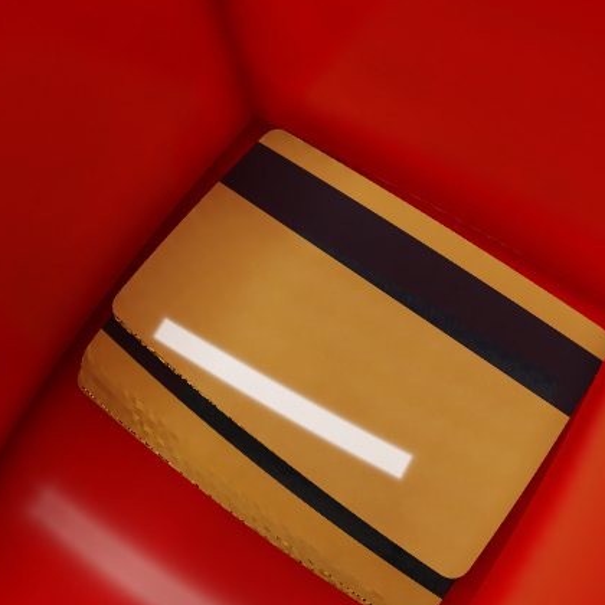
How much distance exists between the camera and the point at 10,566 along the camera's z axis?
0.347ft

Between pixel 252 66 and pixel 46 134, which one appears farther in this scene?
pixel 252 66

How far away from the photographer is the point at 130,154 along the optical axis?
0.11 m

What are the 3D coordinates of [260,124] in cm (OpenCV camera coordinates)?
(-1.1, -4.4, 13.7)

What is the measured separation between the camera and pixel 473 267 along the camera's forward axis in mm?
105

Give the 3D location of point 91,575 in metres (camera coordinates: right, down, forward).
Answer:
(-0.045, 0.055, 0.103)

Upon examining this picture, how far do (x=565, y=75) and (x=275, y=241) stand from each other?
2.52 inches

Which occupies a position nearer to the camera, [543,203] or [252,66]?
[543,203]

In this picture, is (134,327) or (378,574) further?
(134,327)

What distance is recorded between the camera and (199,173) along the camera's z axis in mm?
132

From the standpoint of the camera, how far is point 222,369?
10.5 centimetres

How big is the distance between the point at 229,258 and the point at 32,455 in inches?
2.44

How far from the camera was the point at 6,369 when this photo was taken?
0.352 ft

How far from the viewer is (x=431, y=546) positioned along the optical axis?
0.288ft

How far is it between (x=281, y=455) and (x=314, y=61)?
7.3 cm

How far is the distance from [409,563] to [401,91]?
83 millimetres

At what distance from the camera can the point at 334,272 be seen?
0.11m
